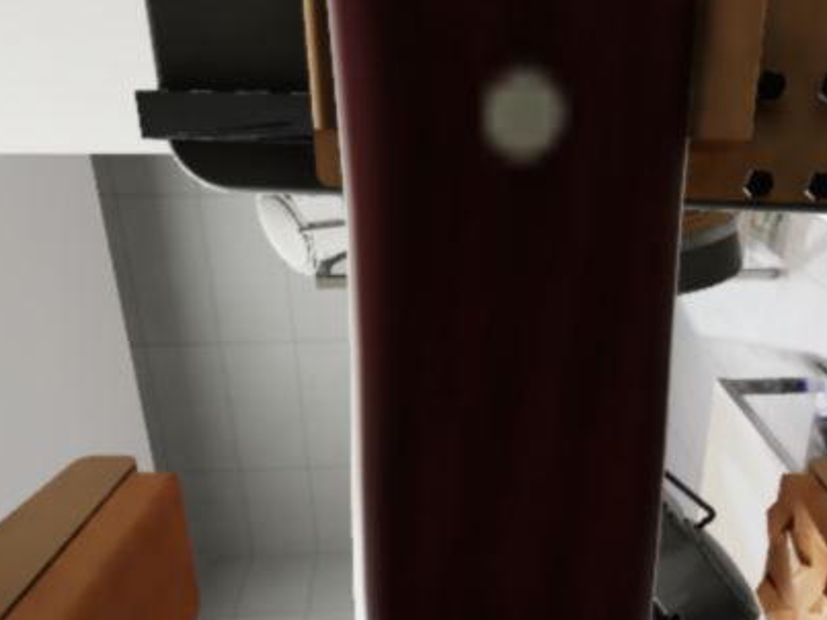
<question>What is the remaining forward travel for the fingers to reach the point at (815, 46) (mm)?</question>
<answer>Looks like 61 mm.</answer>
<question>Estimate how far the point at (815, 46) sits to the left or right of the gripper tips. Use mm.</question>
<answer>Roughly 42 mm to the right.</answer>
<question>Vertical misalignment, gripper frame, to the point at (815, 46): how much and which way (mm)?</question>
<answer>It's 34 mm up.</answer>
